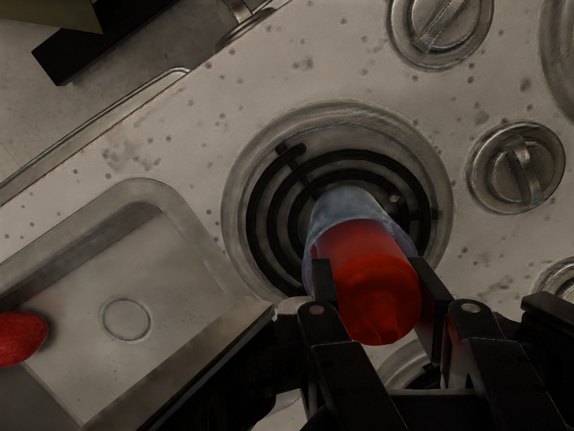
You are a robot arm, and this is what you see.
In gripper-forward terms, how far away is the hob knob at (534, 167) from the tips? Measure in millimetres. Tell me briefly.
73 mm more.
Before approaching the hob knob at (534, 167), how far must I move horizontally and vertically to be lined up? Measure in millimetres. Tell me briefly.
97 mm right and 27 mm up, then it's aligned.
